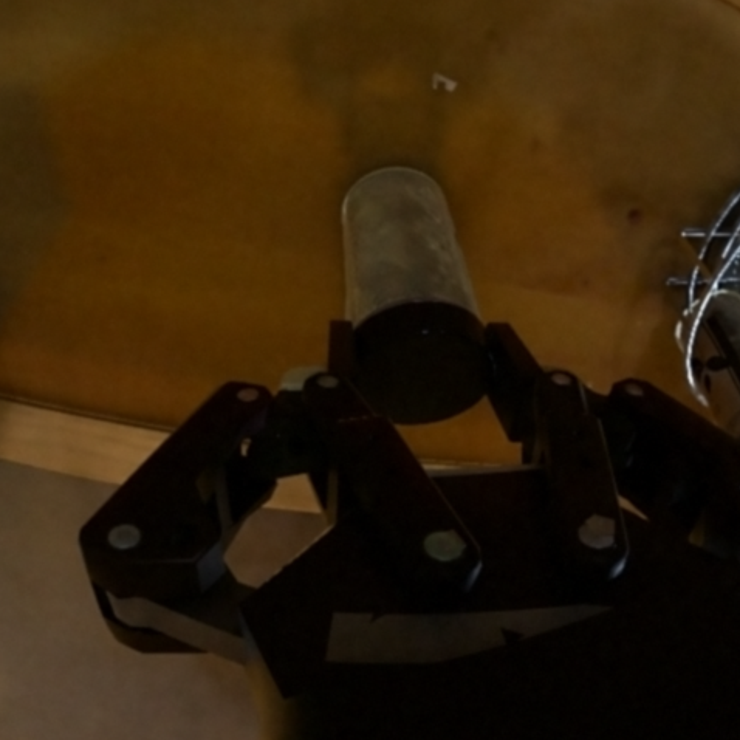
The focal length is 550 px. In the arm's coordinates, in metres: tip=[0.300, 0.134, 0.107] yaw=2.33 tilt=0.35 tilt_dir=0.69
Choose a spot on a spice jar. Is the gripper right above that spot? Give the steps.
Spice jar: at (417, 246)
Spot straight below the gripper: (401, 220)
Gap right in the image ~ -0.001 m
Gap up in the image ~ 0.023 m, ignoring height (the point only appears below the landing spot because of the viewpoint)
Image right, in the arm's axes = (cos(yaw), sin(yaw)) = (cos(2.33), sin(2.33)) = (-0.688, 0.725)
Image up, in the arm's axes = (-sin(yaw), cos(yaw)) = (-0.725, -0.688)
Move = gap right * image right + gap up * image up = -0.001 * (-0.688, 0.725) + 0.023 * (-0.725, -0.688) = (-0.016, -0.017) m
Goal = tip + move = (0.300, 0.134) + (-0.016, -0.017) = (0.284, 0.117) m
Distance to move = sqrt((-0.016)**2 + (-0.017)**2) = 0.023 m
Lined up (within 0.02 m)? 0.023 >= 0.02, so no
